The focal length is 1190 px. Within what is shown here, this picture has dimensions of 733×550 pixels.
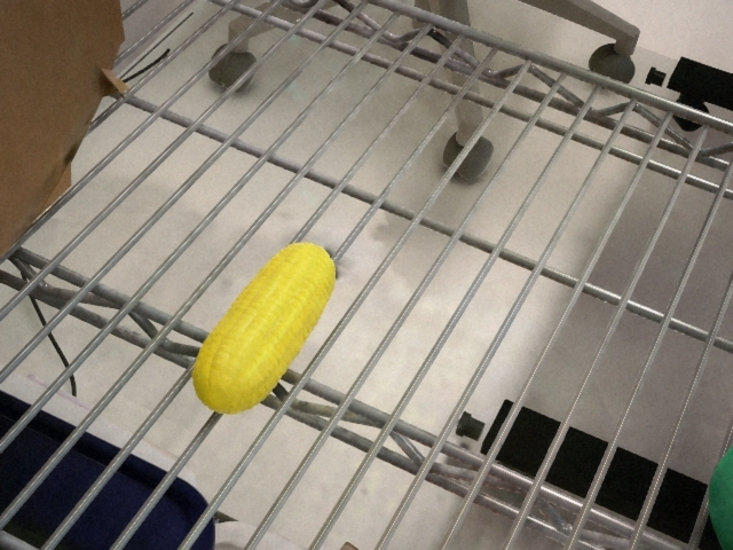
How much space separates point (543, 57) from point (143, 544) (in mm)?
419

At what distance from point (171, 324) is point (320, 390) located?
0.220ft

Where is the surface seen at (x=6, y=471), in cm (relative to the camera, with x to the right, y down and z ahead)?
(-25.4, 13.8, 84.1)

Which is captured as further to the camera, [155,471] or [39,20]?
[155,471]

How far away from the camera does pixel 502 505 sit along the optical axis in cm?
47.3

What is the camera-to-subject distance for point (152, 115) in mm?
579

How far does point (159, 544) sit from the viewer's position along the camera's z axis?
807 millimetres

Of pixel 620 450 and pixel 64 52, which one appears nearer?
pixel 64 52

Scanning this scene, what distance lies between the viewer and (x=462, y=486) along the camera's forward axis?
47.7 cm

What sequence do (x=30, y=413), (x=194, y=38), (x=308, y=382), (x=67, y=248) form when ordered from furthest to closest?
(x=194, y=38) → (x=67, y=248) → (x=308, y=382) → (x=30, y=413)

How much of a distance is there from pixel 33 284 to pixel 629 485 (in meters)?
0.89

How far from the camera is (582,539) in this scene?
46.0cm

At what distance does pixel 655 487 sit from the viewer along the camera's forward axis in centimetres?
45.5

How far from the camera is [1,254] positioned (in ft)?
1.61

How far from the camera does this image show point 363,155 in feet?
1.89

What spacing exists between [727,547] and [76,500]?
0.53 metres

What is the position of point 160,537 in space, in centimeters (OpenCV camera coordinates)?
(-14.0, 17.9, 81.1)
